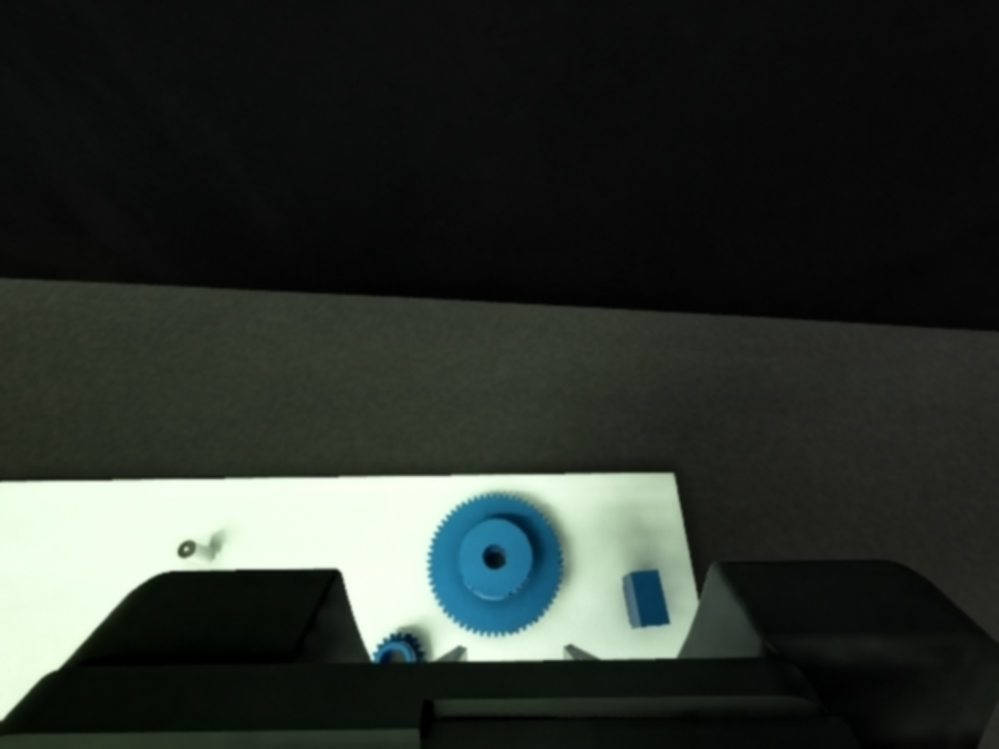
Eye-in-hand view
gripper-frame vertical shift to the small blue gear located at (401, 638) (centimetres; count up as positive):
-5.2
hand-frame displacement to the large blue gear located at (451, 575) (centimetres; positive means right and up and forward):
[-2.6, -3.6, 7.3]
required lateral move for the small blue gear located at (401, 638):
left
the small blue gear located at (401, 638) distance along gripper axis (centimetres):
5.3
